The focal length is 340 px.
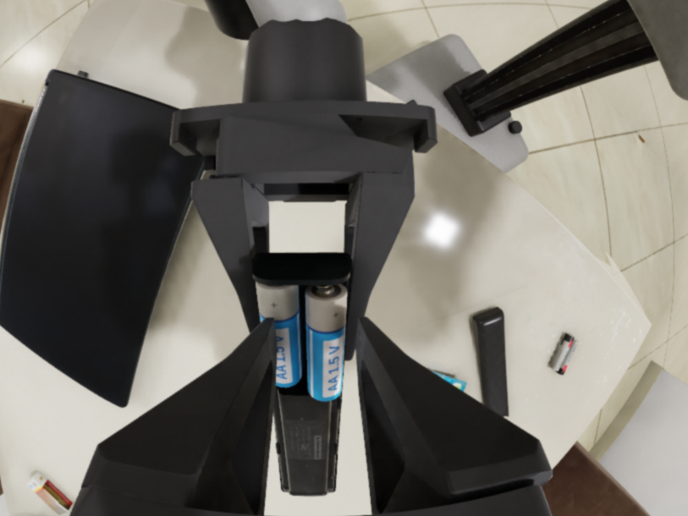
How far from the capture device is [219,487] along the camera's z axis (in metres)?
0.045

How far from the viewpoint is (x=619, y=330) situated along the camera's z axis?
1.265ft

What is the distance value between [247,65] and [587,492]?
741 millimetres

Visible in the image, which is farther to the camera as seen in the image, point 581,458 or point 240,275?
point 581,458

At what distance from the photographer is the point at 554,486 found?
0.456 m

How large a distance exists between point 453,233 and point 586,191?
1.288 m

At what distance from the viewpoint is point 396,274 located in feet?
1.119

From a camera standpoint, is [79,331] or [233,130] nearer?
[233,130]

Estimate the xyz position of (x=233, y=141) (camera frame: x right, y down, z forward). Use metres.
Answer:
(-0.038, -0.041, 0.110)

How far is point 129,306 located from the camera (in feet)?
0.969

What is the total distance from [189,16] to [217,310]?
321 millimetres

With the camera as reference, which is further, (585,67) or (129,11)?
(585,67)

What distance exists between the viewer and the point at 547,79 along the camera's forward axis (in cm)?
50.7

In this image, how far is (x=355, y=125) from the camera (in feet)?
0.411

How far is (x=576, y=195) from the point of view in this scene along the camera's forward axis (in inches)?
46.82

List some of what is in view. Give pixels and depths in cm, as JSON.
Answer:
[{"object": "black laptop", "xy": [68, 247], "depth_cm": 27.8}, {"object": "black battery cover", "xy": [497, 388], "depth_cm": 36.5}, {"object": "blue battery", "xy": [332, 338], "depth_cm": 11.4}]

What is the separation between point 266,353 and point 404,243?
0.261 meters

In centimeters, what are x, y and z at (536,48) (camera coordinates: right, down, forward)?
(35.0, -37.2, 46.4)
